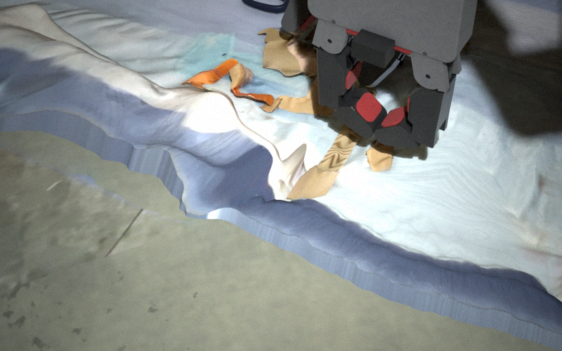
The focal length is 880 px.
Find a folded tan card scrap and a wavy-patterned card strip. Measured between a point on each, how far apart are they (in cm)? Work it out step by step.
Folded tan card scrap: pixel (377, 151), depth ≈ 113.0 cm
Wavy-patterned card strip: pixel (315, 186), depth ≈ 110.4 cm
Offset across the image ≈ 9.3 cm
Depth offset = 113.0 - 110.4 = 2.6 cm
Distance = sqrt(offset across the image^2 + depth offset^2) = sqrt(9.3^2 + 2.6^2) = 9.7 cm
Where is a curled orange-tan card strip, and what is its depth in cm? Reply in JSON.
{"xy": [240, 74], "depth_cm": 118.3}
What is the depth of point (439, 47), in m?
0.912
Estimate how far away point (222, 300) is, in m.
1.022
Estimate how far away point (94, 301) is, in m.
1.033
